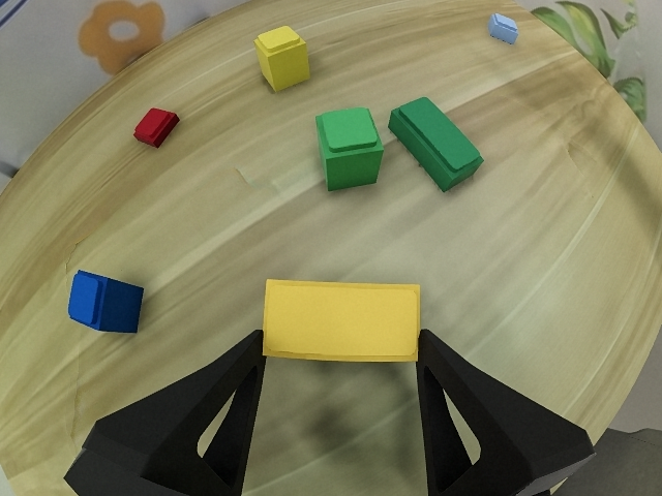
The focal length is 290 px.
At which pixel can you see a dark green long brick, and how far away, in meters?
(423, 122), 0.167 meters

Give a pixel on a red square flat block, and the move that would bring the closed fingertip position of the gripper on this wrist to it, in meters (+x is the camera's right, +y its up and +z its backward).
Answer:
(149, 134), offset (-0.150, 0.129, -0.075)

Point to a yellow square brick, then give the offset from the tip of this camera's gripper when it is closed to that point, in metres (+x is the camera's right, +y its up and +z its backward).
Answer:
(290,49), offset (-0.034, 0.184, -0.063)

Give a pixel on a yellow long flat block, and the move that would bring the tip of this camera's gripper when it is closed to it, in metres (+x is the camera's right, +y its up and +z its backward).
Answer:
(387, 322), offset (0.018, 0.009, 0.005)

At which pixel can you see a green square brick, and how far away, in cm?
(351, 160), 15.0 cm

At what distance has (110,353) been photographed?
0.501 feet

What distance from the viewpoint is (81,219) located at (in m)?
0.183

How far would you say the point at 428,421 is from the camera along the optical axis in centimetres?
8.4

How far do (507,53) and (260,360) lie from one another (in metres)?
0.372

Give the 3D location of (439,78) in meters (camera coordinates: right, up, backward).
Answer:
(0.096, 0.151, -0.211)

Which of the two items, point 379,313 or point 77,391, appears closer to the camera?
point 379,313

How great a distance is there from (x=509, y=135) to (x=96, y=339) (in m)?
0.362

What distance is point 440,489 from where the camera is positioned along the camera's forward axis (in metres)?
0.066

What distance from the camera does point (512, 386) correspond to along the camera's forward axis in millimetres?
142

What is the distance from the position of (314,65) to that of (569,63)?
1.152ft

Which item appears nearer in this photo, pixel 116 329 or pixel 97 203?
pixel 116 329

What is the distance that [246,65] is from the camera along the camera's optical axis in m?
0.221

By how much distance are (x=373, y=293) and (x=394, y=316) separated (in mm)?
12

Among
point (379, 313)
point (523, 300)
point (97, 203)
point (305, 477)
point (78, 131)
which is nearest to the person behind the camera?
point (379, 313)

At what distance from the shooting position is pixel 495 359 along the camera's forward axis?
14.8 centimetres

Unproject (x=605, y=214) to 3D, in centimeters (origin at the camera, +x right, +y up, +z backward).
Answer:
(24.8, 3.0, -17.3)

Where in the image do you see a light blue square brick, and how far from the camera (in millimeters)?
[510, 33], 222 millimeters

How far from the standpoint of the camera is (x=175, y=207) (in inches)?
7.15
